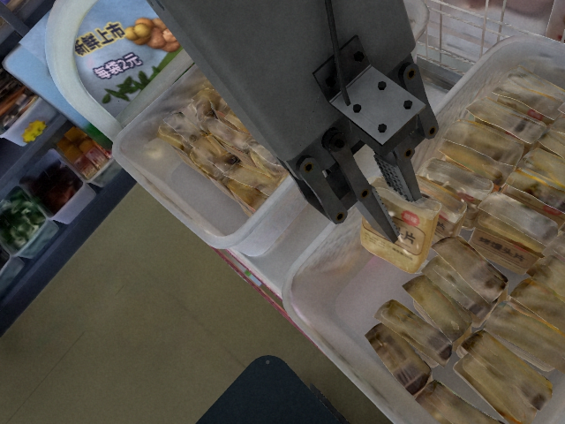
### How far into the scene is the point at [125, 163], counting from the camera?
around 459 mm

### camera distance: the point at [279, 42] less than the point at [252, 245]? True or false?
true

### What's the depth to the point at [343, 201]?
around 261 mm

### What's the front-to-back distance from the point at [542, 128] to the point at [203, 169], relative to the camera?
around 97 mm

